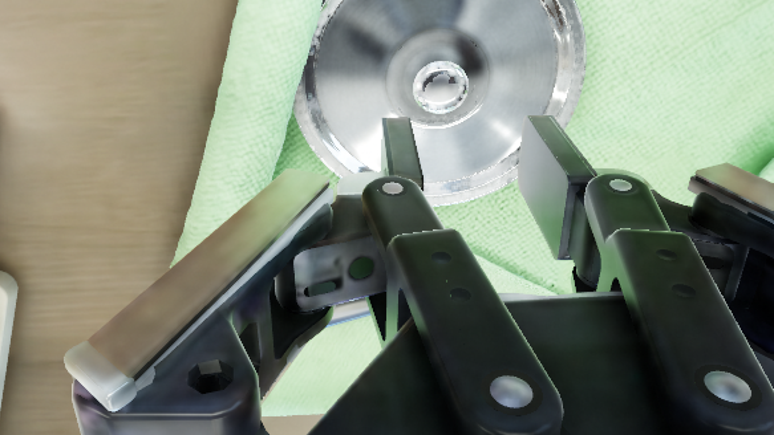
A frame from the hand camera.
the point at x=511, y=210 along-axis offset from the fingertips (centimeters): 5
the point at x=511, y=210 vertical offset from gripper line, end-effector frame (centimeters; count up as positive): -5
left or right from the gripper to the point at x=511, y=210: right
